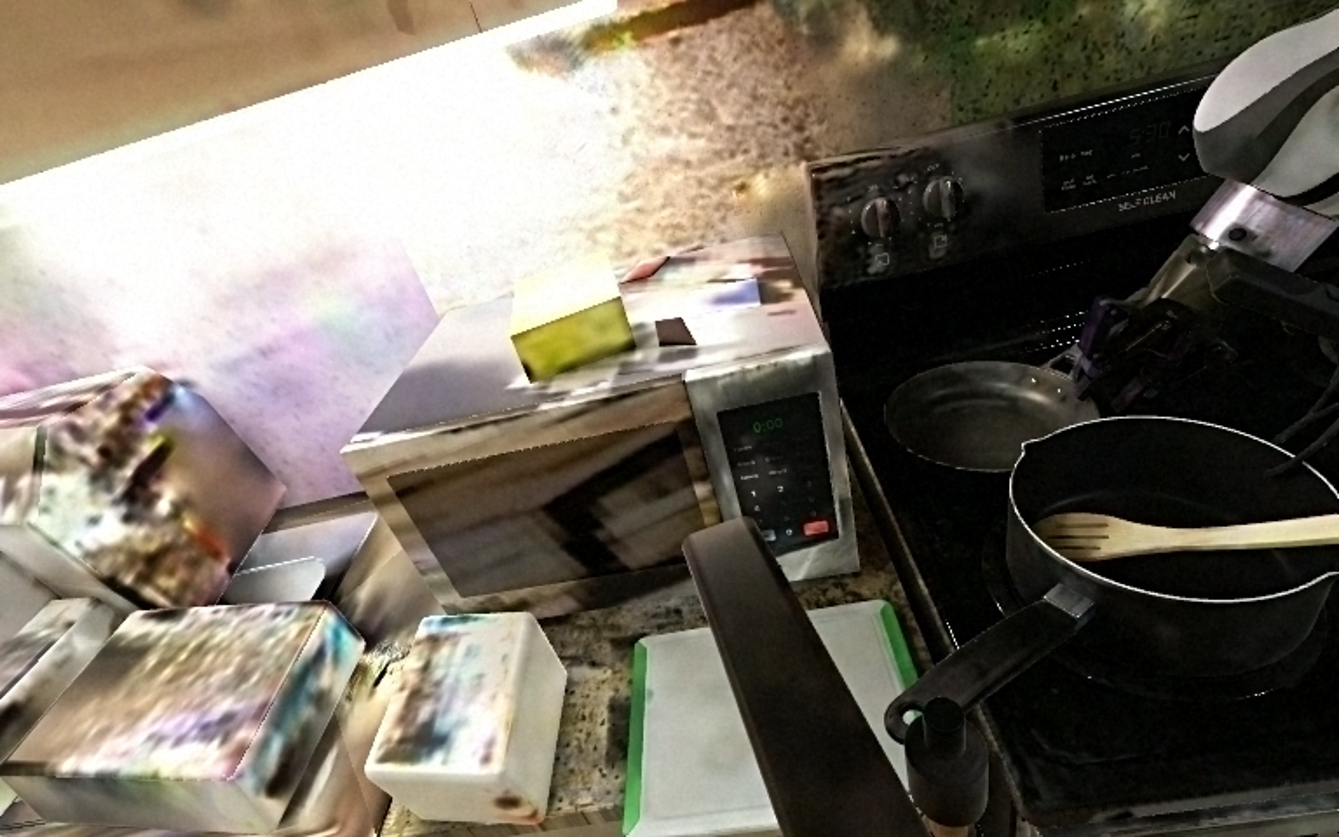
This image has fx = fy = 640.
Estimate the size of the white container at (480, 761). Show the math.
Actual size ≈ 15.8 cm
Edge pixels: (390, 702), (559, 728)
Apparent size = √((559 − 390)² + (728 − 702)²) = 171 px
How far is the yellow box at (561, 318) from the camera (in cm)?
59.2
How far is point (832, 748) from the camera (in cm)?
17.0
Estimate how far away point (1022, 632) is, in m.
0.440
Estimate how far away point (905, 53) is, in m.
0.770
